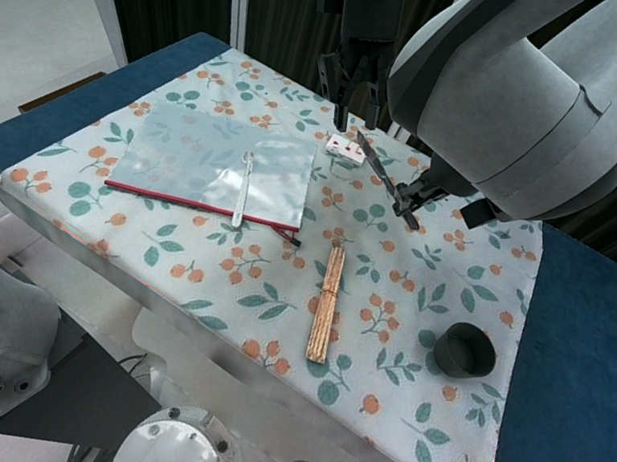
The front-to-back separation from the dark cup at (454, 350) back to the spot at pixel (419, 22) is 0.287 metres.
The front-to-back separation from the knife at (361, 140) back to the spot at pixel (334, 158) is 0.119 metres.
The front-to-back separation from the spot at pixel (501, 28) back to the zip bag at (157, 159) is 0.454 metres.
The front-to-back separation from the spot at pixel (70, 330) back to the spot at pixel (577, 379) is 0.127 metres.
The image puts the long-handled spoon at (241, 199) at a depth of 0.615 metres.
